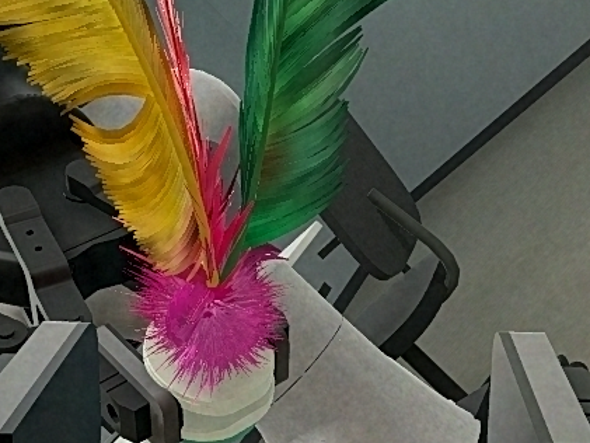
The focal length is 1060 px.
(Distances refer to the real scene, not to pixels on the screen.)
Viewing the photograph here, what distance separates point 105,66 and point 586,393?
0.142m

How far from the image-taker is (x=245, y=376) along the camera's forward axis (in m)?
0.307

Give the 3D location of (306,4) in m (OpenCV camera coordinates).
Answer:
(0.003, -0.053, 0.259)

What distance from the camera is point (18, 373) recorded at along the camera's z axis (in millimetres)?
134

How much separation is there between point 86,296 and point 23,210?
35mm

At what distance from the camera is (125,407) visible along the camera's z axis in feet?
0.981

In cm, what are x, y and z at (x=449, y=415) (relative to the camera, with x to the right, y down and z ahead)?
(12.2, 15.4, 83.6)

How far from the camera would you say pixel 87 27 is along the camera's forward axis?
232mm

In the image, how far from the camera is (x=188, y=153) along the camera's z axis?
0.272m

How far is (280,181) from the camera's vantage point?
28.2 cm

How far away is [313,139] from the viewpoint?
27.9 cm

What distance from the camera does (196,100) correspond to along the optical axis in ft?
2.712

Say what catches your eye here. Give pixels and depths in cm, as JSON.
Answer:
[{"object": "feathered shuttlecock", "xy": [111, 44], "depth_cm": 24.0}]

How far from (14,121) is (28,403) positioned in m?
0.259

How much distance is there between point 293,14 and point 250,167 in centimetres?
4.1
